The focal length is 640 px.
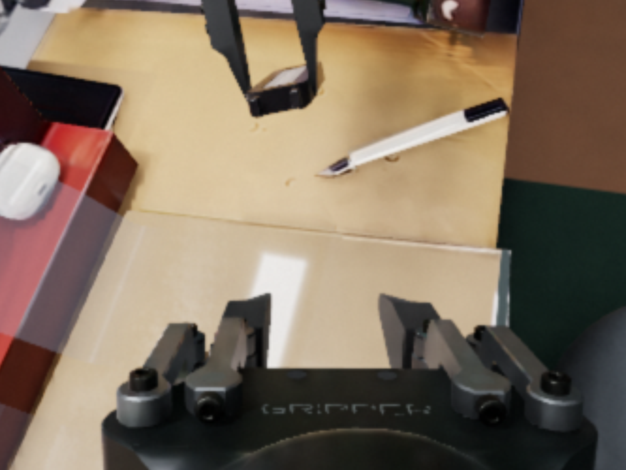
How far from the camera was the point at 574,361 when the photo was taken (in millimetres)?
905

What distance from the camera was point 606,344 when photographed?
892 millimetres

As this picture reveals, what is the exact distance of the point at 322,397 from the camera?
0.427ft

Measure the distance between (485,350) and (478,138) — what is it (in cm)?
36.2

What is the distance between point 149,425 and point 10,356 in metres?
0.331

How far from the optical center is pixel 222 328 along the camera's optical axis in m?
0.151

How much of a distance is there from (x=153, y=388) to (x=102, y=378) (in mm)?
345

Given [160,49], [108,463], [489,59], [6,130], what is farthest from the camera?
[160,49]

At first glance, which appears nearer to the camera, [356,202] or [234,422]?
[234,422]

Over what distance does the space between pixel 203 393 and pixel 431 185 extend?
1.254 ft

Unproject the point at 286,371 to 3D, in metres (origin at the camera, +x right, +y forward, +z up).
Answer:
(-0.006, 0.143, -0.030)

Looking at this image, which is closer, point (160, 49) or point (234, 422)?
point (234, 422)

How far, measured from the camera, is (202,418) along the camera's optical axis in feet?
0.383

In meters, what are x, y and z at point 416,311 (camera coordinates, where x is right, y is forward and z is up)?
(0.031, 0.193, -0.023)

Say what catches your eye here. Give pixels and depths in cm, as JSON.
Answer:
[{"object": "flat tan slab", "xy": [183, 151], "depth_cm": 52.0}]

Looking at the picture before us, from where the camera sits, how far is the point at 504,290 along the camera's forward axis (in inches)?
16.91

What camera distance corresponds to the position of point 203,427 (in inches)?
4.62

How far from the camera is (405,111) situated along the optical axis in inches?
20.11
